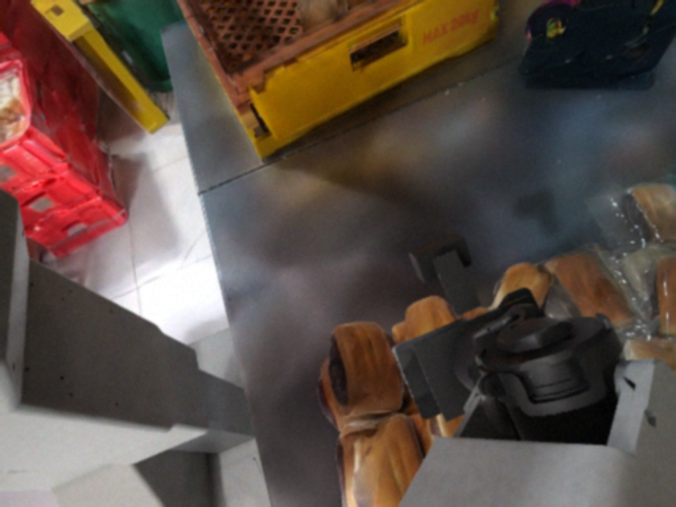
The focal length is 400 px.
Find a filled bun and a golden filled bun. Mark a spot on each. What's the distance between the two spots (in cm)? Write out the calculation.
Filled bun: at (367, 431), depth: about 48.8 cm
Golden filled bun: at (353, 374), depth: about 48.5 cm
Difference in the image plane: about 7.2 cm
Depth difference = 48.8 - 48.5 = 0.3 cm
Straight-line distance = sqrt(difference in the image plane^2 + depth difference^2) = sqrt(7.2^2 + 0.3^2) = 7.2 cm
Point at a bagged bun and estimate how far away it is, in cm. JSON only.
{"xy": [648, 301], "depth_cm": 51.7}
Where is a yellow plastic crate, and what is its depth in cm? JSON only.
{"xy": [314, 79], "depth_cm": 71.2}
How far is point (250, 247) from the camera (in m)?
0.72
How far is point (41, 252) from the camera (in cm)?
178.9
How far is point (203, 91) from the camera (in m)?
0.96
